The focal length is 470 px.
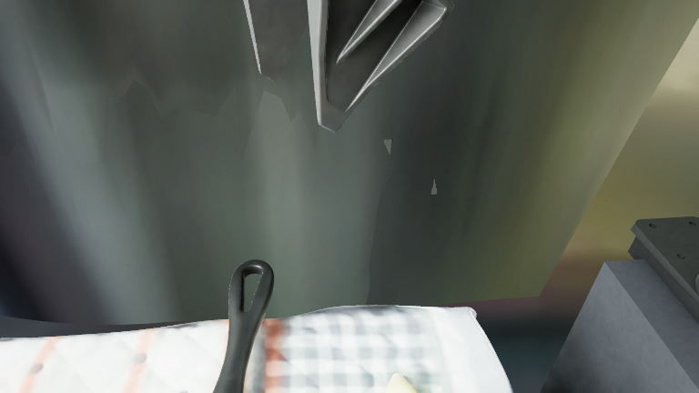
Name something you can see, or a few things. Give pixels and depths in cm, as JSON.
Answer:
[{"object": "black frying pan", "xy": [234, 358], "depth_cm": 31.1}]

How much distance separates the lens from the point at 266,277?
1.178 feet

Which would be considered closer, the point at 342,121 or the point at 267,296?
the point at 342,121

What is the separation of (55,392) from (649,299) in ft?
1.501

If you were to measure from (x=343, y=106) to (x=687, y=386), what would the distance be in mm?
324

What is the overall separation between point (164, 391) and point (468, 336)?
0.221 m

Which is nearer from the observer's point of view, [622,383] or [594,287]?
[622,383]

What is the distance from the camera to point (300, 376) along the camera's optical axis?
32.9 cm

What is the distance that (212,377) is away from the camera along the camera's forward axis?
32.6 centimetres

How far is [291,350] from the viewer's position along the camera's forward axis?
1.127 feet

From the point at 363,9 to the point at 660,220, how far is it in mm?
384

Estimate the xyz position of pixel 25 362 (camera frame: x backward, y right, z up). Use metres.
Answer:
(-0.333, -0.231, -0.118)

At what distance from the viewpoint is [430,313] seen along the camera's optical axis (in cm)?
37.4

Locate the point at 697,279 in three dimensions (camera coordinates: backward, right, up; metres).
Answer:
(-0.375, 0.279, -0.067)

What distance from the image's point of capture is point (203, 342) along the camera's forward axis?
0.348 metres

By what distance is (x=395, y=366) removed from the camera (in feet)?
1.098

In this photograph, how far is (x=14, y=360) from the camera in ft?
1.095

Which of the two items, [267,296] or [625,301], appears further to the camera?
[625,301]
